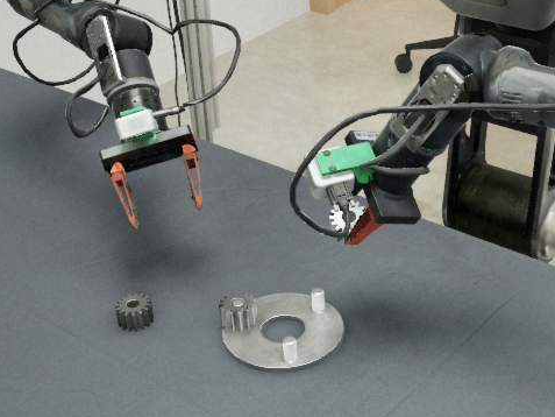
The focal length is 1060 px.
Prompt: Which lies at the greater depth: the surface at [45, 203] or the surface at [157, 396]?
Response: The surface at [45, 203].

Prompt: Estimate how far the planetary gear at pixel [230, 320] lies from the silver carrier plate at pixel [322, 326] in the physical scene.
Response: 4.1 inches.

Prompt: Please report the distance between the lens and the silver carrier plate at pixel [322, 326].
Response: 47.0 inches.

